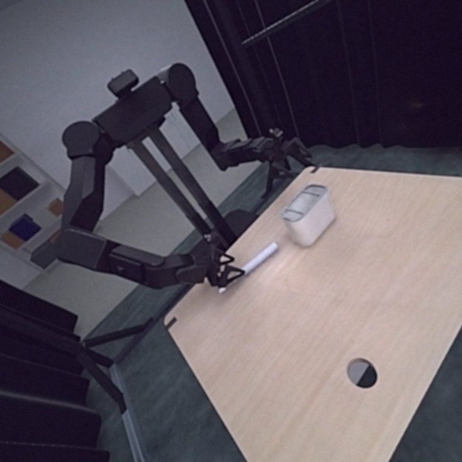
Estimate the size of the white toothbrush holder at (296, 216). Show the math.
True span ≈ 15.4 cm
Edges: (290, 234), (329, 193)
Apparent span = √((329 - 290)² + (234 - 193)²) = 57 px
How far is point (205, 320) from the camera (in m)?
0.68
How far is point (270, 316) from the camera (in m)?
0.59
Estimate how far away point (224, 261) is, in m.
0.73
